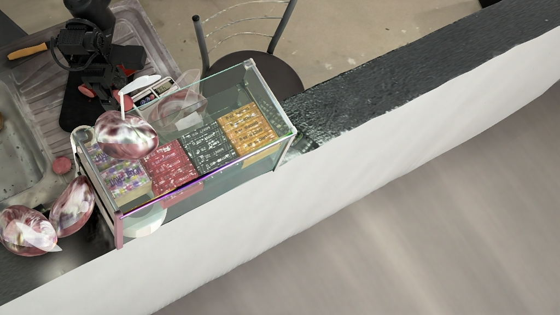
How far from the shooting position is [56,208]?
162.7 centimetres

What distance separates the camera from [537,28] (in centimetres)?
220.0

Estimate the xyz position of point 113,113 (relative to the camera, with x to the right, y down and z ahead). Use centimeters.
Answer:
(-33.8, -8.9, 148.3)

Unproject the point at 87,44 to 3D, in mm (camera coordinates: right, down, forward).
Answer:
(-409, -241, 1552)

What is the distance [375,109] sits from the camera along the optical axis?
1.97m

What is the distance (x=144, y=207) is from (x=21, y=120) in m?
0.69

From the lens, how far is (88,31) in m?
1.56

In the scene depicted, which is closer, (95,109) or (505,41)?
(95,109)

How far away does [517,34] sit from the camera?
2.17 meters

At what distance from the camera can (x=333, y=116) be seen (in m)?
1.94

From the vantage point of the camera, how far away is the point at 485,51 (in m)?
2.13

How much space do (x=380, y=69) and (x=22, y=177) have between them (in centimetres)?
102.6

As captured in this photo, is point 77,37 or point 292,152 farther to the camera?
point 292,152

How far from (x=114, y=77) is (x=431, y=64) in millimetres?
888

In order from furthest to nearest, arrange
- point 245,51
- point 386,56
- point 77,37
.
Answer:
point 245,51, point 386,56, point 77,37

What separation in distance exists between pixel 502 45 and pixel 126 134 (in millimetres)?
1221

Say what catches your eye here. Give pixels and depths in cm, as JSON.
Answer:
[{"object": "knife", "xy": [42, 47], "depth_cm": 201.4}, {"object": "dark stool", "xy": [280, 75], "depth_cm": 241.5}, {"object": "glass display case", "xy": [224, 144], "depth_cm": 158.0}]

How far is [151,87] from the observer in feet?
6.64
